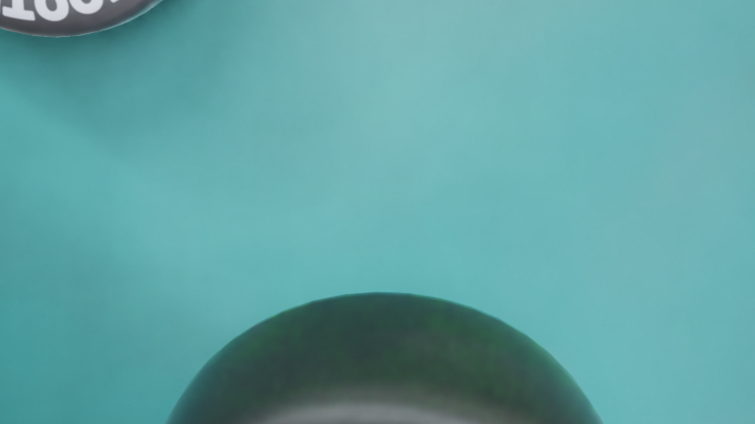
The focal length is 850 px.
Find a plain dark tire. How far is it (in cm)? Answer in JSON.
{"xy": [345, 391], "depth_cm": 7.1}
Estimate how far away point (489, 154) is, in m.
0.151
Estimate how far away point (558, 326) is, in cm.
16.6
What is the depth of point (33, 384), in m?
0.175
